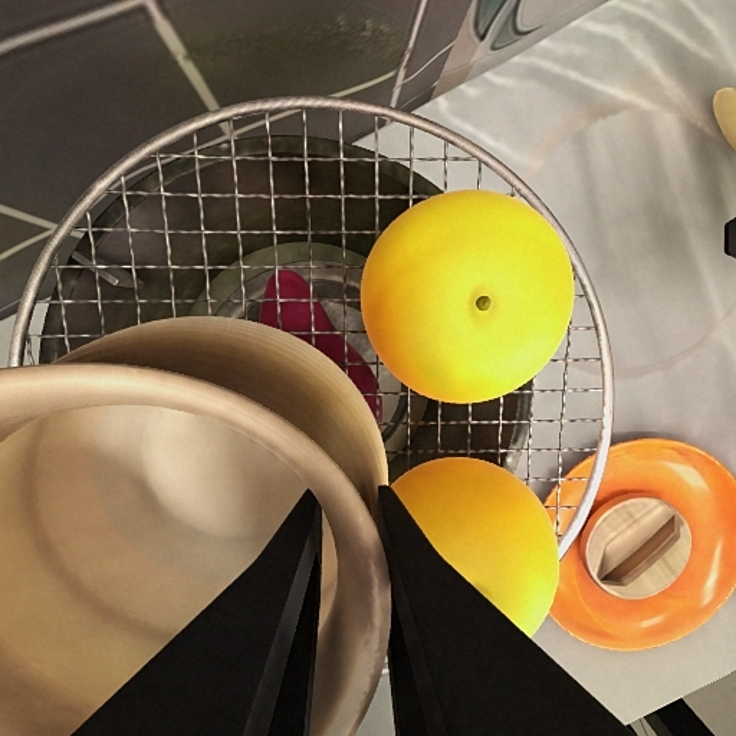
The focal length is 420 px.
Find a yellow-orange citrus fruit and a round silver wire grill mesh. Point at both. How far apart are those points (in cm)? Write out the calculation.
Yellow-orange citrus fruit: pixel (433, 322), depth ≈ 13.0 cm
Round silver wire grill mesh: pixel (604, 440), depth ≈ 19.1 cm
Gap in the image plane ≈ 9.9 cm
Depth gap = 19.1 - 13.0 = 6.1 cm
Straight-line distance = √(gap in the image plane² + depth gap²) = √(9.9² + 6.1²) = 11.6 cm
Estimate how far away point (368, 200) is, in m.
0.210
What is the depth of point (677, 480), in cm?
37.9
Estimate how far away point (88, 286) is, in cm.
19.3
